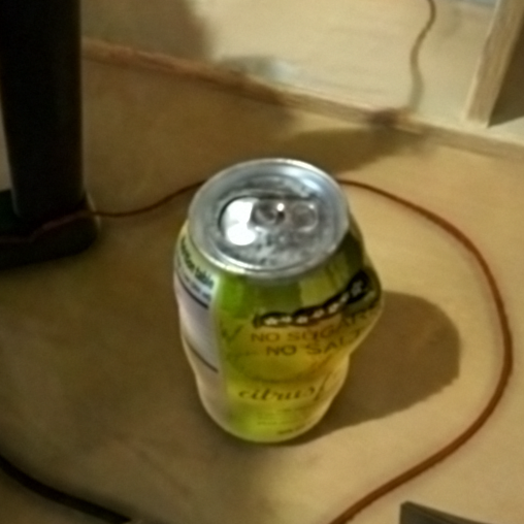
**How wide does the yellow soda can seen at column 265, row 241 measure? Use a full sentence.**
In reality, the yellow soda can seen at column 265, row 241 is 3.0 inches wide.

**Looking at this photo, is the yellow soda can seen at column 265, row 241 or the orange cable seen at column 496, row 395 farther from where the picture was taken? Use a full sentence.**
From the camera's viewpoint, the farther of the yellow soda can seen at column 265, row 241 and the orange cable seen at column 496, row 395 is the orange cable.

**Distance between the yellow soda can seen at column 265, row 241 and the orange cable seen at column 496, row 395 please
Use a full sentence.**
In the real scene, the yellow soda can seen at column 265, row 241 and the orange cable seen at column 496, row 395 are separated by 6.2 inches, point to point.

